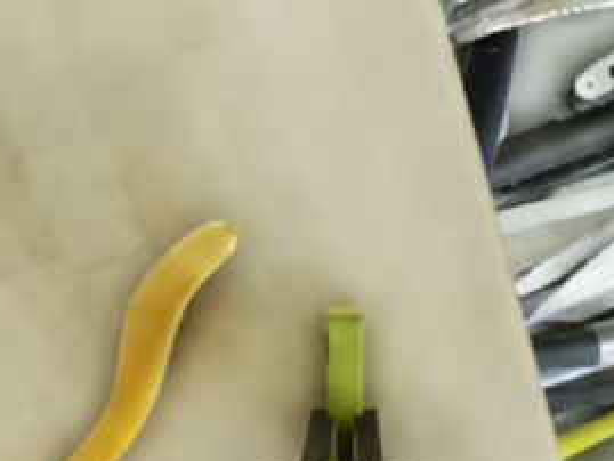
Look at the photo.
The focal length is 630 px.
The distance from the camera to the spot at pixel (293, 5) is 16.4 centimeters.
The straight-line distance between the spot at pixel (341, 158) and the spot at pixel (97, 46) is 6.6 centimeters.
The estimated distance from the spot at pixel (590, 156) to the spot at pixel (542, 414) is 20.3 centimeters.
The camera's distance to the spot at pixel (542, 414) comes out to 17.2 centimeters.
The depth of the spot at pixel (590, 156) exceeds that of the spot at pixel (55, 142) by 15.8 centimeters.
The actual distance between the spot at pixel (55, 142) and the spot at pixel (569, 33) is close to 26.5 centimeters.
